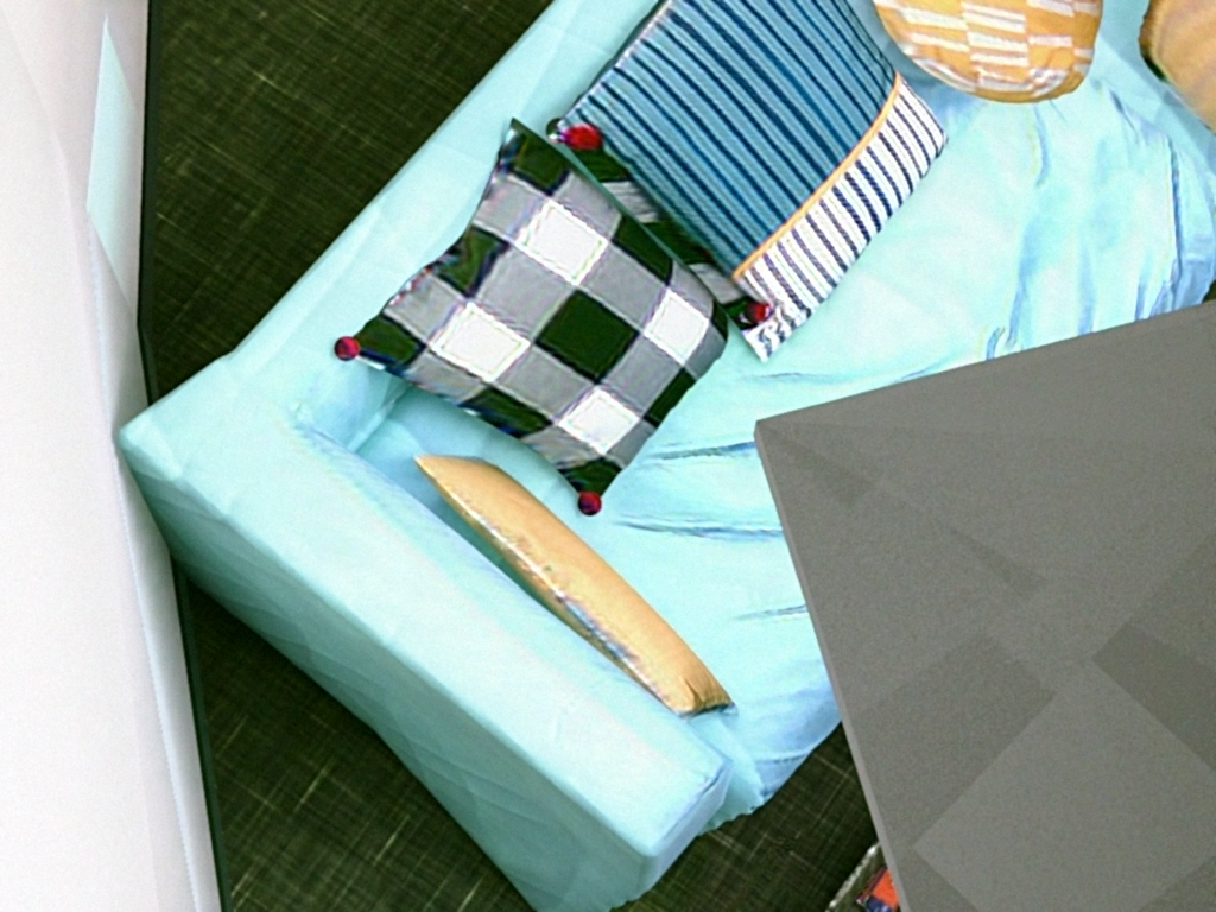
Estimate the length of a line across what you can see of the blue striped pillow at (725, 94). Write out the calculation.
Physical span ≈ 46.2 cm
Opposite edges: (649, 11), (865, 247)
Span in the image = √((865 - 649)² + (247 - 11)²) = 320 px
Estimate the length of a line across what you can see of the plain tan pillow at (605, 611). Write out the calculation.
Physical span ≈ 49.9 cm
Opposite edges: (448, 454), (707, 713)
Span in the image = √((707 - 448)² + (713 - 454)²) = 366 px
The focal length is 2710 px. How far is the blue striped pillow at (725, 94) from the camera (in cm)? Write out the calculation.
Depth = focal length × physical span / span in the image = 2710 × 46.2 / 320 = 391.3 cm
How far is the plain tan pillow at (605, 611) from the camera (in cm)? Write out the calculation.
Depth = focal length × physical span / span in the image = 2710 × 49.9 / 366 = 369.5 cm
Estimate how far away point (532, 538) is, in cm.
355.1
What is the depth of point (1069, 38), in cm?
382.9
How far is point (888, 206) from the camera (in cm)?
384.2
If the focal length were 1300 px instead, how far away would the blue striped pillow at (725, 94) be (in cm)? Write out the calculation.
Depth = focal length × physical span / span in the image = 1300 × 46.2 / 320 = 187.7 cm
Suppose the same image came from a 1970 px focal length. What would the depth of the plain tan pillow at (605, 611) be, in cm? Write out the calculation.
Depth = focal length × physical span / span in the image = 1970 × 49.9 / 366 = 268.6 cm
